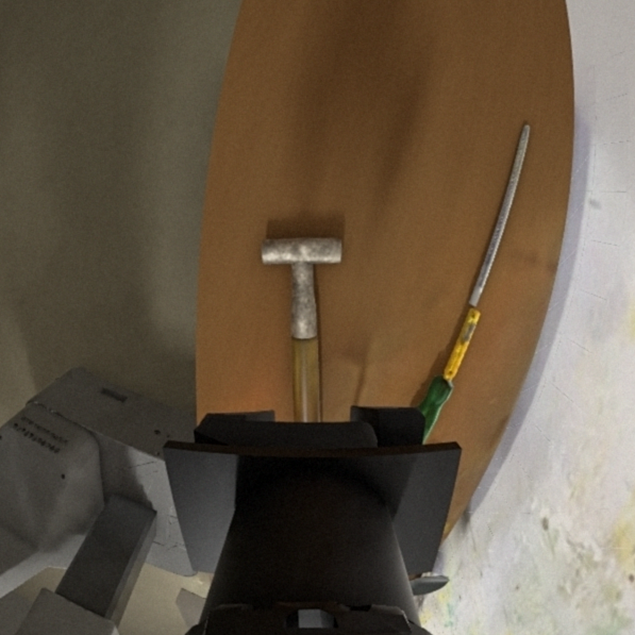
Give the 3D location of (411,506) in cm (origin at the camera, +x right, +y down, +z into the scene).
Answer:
(3.3, 6.8, 10.6)

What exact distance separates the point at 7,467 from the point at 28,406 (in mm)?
151

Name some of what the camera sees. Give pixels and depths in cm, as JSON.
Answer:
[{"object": "hammer", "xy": [302, 381], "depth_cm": 28.7}]

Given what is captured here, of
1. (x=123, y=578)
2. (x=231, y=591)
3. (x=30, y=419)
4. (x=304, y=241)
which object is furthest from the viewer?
(x=30, y=419)

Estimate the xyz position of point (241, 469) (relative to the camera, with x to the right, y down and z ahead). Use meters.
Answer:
(-0.025, 0.050, 0.104)

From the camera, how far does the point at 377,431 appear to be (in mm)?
134

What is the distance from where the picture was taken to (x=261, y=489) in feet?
0.319

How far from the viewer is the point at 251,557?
0.218ft

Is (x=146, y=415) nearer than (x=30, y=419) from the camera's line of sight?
No

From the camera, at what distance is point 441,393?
292 mm

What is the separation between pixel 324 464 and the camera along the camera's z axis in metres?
0.103

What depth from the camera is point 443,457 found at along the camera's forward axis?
0.104 meters

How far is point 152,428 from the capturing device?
67.8 cm

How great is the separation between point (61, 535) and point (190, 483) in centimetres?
75.5

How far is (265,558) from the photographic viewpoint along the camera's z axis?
6.5 cm

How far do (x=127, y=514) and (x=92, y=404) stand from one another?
268mm

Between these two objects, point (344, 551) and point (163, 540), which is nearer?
point (344, 551)

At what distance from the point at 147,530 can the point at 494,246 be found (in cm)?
83.5
